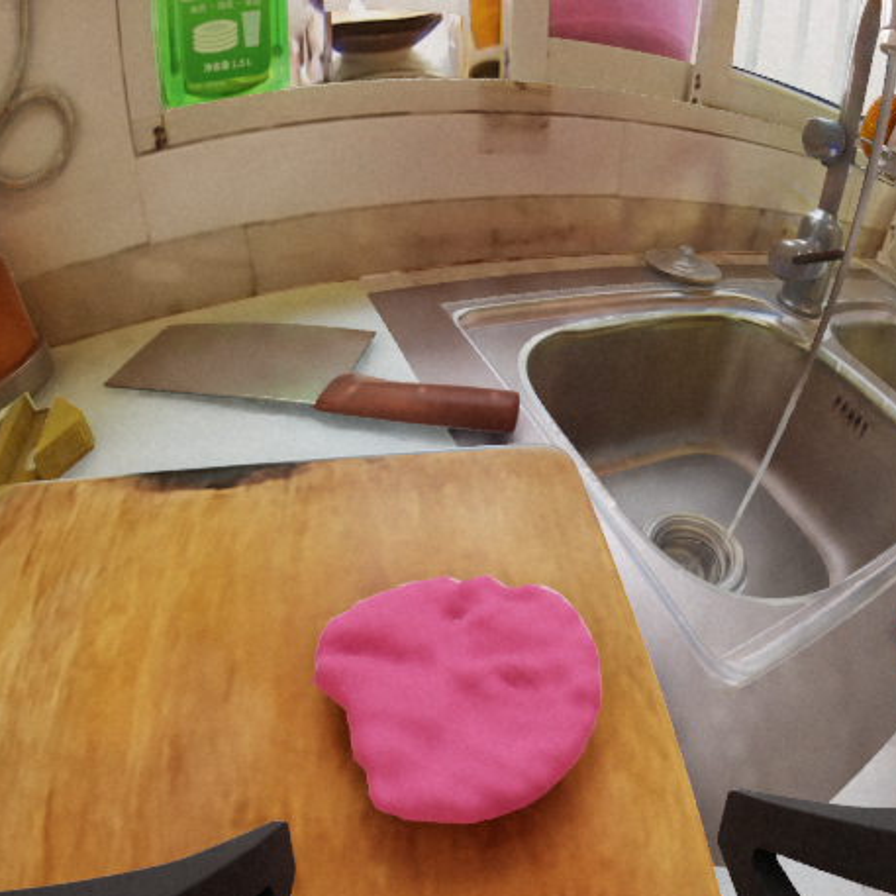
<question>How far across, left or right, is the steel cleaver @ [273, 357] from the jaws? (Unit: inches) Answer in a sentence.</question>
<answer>Laterally, the steel cleaver @ [273, 357] lies away from the gripper tips by 5.3 inches left.</answer>
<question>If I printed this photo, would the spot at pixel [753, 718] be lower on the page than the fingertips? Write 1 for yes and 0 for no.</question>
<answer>0.</answer>
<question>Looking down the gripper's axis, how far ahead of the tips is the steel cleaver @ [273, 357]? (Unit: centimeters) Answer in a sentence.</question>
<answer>The gripper's remaining advance to be level with the steel cleaver @ [273, 357] is 26.3 centimeters.</answer>
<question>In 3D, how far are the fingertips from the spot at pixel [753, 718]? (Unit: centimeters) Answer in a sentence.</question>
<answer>Measured from the fingertips, the spot at pixel [753, 718] is 14.3 centimeters away.</answer>
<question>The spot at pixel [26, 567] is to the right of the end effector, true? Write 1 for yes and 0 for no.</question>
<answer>0</answer>
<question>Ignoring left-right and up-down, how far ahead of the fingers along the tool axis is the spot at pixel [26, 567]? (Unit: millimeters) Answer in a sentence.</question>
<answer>In the pointing direction, the distance still to close between the jaws and the spot at pixel [26, 567] is 102 millimeters.</answer>
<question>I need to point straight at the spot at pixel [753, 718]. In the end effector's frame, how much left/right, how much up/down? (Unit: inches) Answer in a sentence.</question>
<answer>In the end effector's frame, pointing the fingers straight at the spot at pixel [753, 718] calls for a shift of 4.2 inches right and 1.0 inches down.</answer>
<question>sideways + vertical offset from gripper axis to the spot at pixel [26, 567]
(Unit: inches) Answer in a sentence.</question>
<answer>The sideways and vertical offset from the gripper's axis to the spot at pixel [26, 567] is 8.1 inches left and 1.2 inches up.</answer>
